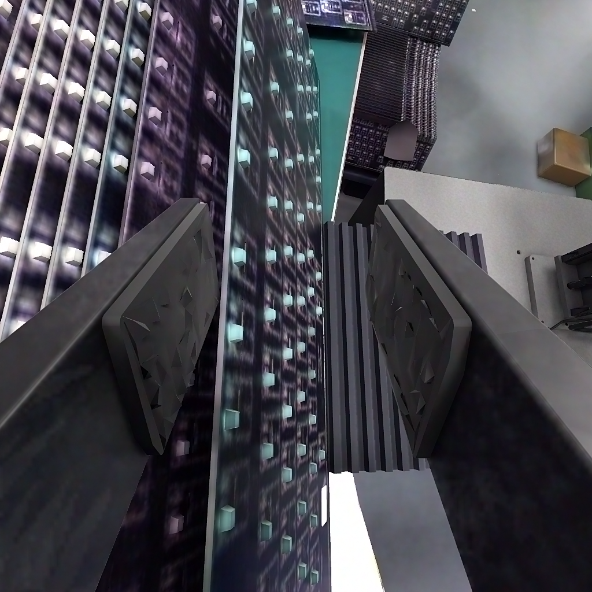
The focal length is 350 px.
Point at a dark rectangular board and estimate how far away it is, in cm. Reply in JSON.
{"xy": [280, 130], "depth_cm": 13.6}
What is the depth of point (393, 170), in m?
0.820
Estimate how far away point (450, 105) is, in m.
1.347
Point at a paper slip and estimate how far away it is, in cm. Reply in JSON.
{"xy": [401, 145], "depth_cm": 92.1}
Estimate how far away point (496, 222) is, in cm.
83.2
